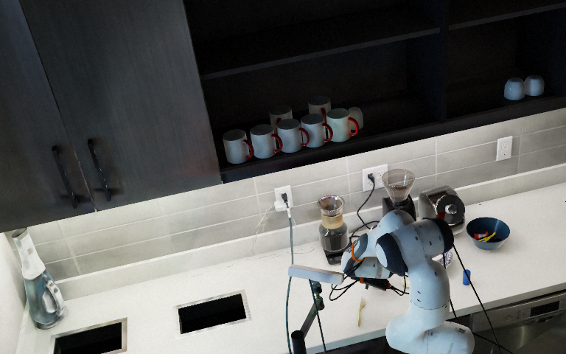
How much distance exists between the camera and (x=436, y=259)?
245.7 centimetres

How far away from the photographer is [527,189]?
2.859 m

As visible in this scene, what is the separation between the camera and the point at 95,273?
2.598 metres

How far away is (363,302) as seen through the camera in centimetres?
238.4

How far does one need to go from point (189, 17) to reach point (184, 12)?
13.53 inches

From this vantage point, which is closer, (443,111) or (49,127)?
(49,127)

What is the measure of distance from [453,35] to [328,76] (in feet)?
1.691

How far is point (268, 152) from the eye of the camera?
212.2 centimetres

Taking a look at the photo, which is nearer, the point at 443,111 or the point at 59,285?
the point at 443,111

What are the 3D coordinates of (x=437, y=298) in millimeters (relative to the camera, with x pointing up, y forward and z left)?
(-325, 1636, -414)

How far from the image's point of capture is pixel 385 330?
228.2 centimetres

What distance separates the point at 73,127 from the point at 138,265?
2.923 feet

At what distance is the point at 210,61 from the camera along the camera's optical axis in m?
2.007

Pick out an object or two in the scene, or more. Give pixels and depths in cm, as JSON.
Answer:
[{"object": "rounded container", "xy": [425, 199], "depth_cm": 263.0}, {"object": "dark blue bowl", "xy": [504, 232], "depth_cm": 258.7}, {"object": "wall cupboard door", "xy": [105, 108], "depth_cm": 188.7}, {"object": "glass coffee carafe", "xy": [338, 236], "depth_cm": 259.2}]

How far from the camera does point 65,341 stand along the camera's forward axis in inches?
97.17

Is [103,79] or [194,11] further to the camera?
[194,11]

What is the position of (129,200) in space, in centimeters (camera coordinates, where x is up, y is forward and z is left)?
(-7.9, 207.3, 52.1)

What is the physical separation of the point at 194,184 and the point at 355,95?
0.758 m
